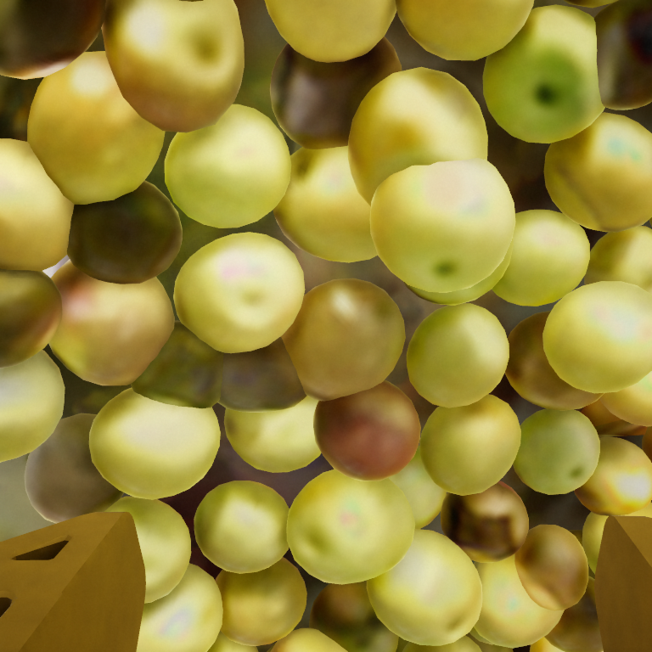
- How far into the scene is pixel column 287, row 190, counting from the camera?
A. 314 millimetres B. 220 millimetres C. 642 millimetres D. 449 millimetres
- B.
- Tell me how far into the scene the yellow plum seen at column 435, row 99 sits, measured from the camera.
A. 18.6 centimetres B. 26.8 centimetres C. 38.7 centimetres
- A.
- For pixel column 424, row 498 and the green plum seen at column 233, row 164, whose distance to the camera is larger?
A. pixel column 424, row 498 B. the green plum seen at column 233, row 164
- A.
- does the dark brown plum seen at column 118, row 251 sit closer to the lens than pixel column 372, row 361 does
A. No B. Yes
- B.
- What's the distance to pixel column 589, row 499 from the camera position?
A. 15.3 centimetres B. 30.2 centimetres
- B.
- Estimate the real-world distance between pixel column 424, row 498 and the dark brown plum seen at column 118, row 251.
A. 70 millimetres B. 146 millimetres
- B.
